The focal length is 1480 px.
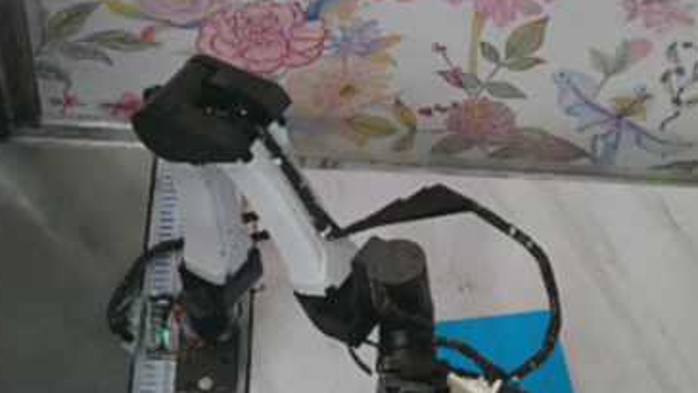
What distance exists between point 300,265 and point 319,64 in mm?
462

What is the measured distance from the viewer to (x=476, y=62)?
184.3cm

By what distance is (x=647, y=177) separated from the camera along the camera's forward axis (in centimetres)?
200.7

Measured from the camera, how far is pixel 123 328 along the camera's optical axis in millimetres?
1754

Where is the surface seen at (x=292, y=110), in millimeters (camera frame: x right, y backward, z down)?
(-73, -1921, -111)

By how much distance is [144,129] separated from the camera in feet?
4.64

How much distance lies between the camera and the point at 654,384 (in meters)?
1.73

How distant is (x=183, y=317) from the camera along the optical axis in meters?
1.71

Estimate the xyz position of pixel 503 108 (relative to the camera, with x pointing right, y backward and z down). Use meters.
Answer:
(0.200, -1.909, -0.114)

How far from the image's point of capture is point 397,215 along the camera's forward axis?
147.7 cm

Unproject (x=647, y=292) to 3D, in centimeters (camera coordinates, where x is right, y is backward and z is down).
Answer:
(37.0, -181.1, 11.9)

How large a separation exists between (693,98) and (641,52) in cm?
11.5

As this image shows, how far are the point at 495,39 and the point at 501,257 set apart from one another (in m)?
0.27

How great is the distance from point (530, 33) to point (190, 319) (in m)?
0.54

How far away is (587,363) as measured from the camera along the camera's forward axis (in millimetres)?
1743

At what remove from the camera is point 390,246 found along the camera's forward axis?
141.4 centimetres

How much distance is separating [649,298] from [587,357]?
0.12 meters

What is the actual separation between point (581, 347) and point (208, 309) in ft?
1.51
